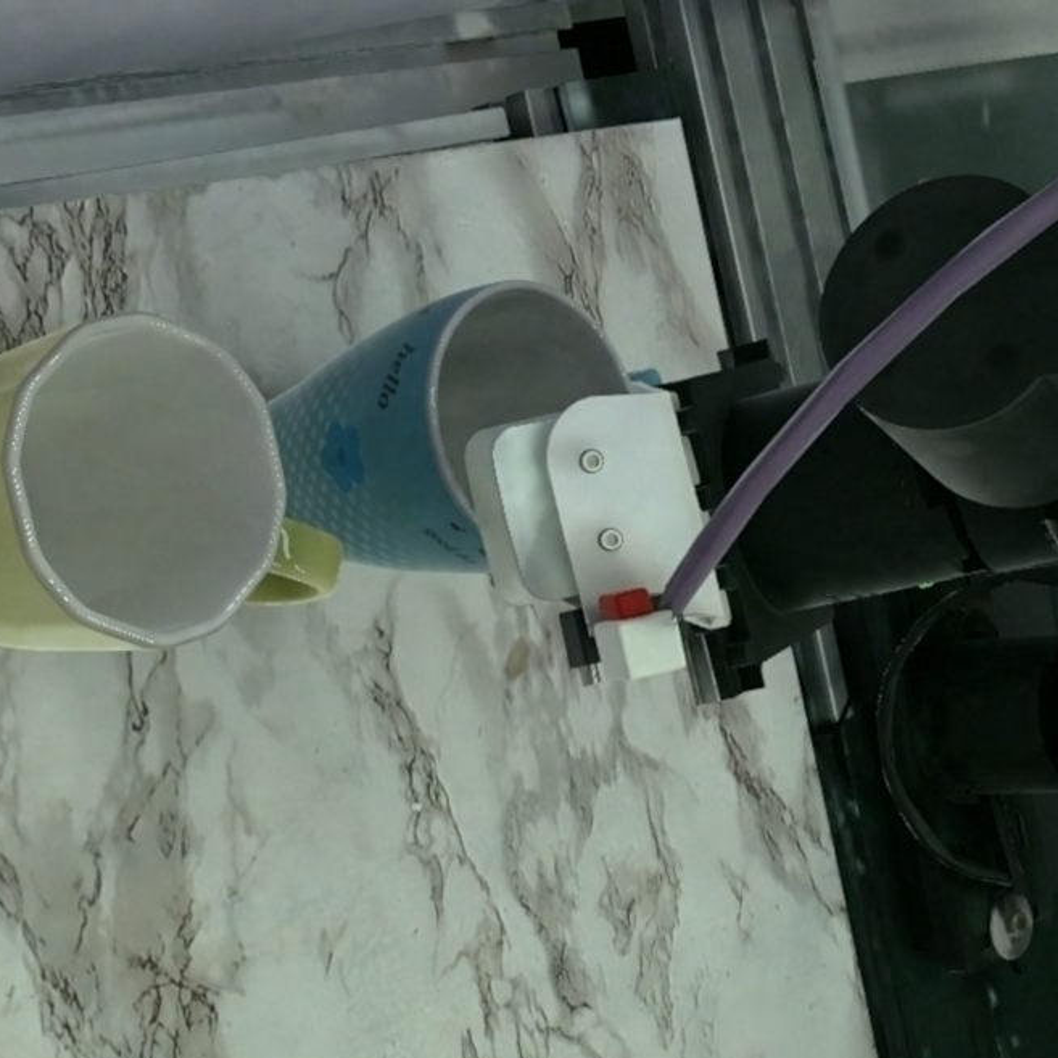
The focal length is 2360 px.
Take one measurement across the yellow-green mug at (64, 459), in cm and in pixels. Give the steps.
Actual size ≈ 8.2 cm
Edges: (26, 343), (128, 650)
Apparent size = sqrt((128 - 26)^2 + (650 - 343)^2) = 324 px
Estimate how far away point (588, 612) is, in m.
0.530
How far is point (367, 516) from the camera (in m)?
0.683
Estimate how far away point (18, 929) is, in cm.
68.5
